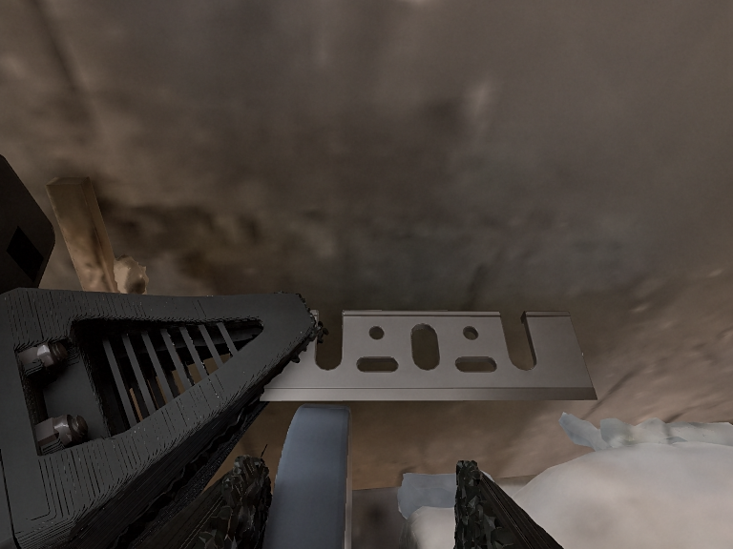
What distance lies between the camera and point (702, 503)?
0.112 m

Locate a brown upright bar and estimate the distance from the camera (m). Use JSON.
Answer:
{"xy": [86, 213], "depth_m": 0.222}

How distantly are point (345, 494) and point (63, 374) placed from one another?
0.077 metres

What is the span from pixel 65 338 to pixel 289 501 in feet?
0.231

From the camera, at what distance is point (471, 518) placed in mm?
77

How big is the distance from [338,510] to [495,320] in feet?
0.255

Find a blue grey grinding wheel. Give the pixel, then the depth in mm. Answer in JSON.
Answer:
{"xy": [298, 501], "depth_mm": 92}

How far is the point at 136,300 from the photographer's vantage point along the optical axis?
13.1 cm

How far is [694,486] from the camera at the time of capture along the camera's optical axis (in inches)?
4.67

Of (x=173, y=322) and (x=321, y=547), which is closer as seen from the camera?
(x=321, y=547)

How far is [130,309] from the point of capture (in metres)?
0.128

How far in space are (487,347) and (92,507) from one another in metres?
0.104

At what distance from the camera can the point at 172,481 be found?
0.371ft

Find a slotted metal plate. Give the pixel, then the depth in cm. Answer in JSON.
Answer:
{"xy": [547, 378], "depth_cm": 13.4}

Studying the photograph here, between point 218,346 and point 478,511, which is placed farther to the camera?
point 218,346

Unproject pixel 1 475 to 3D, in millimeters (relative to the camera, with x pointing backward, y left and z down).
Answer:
(-93, 72, 40)

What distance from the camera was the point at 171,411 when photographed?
111 millimetres

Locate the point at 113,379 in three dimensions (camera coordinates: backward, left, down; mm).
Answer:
(-142, 76, 32)

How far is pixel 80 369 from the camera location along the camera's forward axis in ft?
0.388

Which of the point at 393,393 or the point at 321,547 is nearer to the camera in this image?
the point at 321,547
